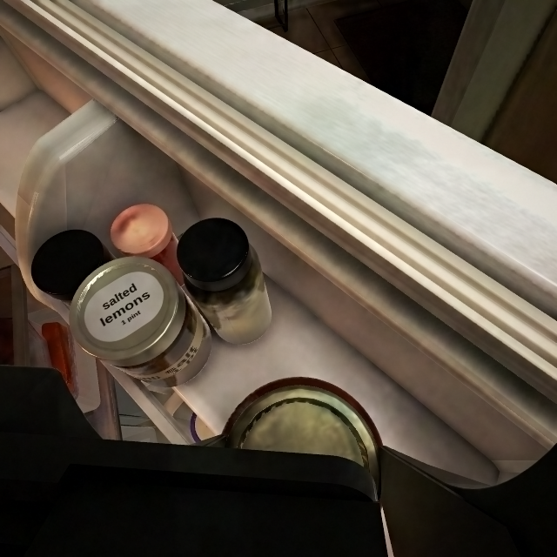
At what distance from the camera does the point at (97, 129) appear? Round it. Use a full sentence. As far as I can tell, the point at (97, 129) is 0.24 m from the camera.
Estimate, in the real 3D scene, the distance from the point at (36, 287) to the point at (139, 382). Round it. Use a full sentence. As the crow flies, the point at (36, 287) to the point at (139, 382) is 0.11 m.
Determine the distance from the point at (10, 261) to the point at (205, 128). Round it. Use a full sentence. The point at (10, 261) and the point at (205, 128) sit about 0.73 m from each other.
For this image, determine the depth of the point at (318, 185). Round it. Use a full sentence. From the lens, the point at (318, 185) is about 0.16 m away.
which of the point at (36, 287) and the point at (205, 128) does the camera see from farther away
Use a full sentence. As for the point at (36, 287) and the point at (205, 128), the farther away is the point at (36, 287).
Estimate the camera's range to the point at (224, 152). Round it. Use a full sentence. The distance between the lens and the point at (224, 152) is 0.17 m.
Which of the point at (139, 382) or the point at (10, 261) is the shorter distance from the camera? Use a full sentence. Looking at the point at (139, 382) and the point at (10, 261), the camera sits closer to the point at (139, 382).
